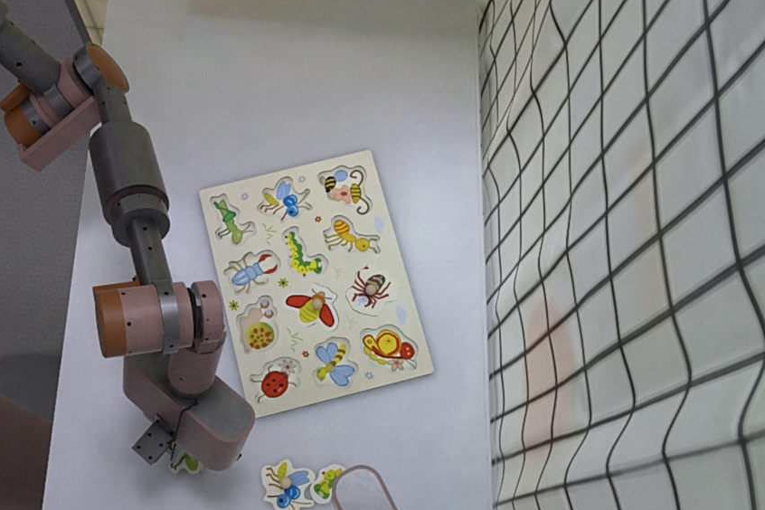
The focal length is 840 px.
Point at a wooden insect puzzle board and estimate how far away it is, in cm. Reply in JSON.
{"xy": [329, 205], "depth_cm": 105.0}
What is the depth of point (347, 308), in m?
1.01
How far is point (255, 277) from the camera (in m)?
1.02
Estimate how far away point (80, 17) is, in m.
1.32
